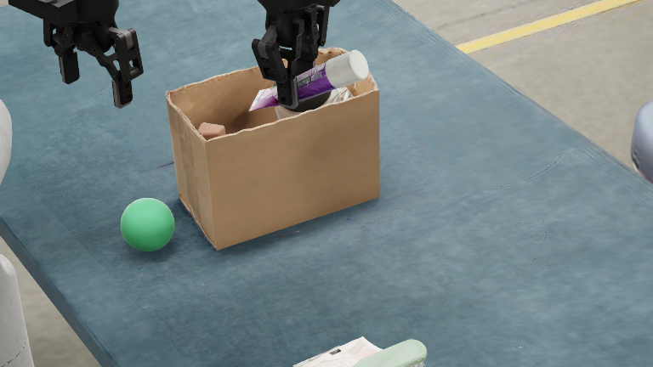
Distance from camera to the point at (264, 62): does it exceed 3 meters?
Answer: no
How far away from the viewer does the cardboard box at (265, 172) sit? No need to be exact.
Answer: around 2.1 meters
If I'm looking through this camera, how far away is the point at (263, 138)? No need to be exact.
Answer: around 2.1 meters
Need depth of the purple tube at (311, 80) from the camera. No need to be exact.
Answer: around 1.9 meters
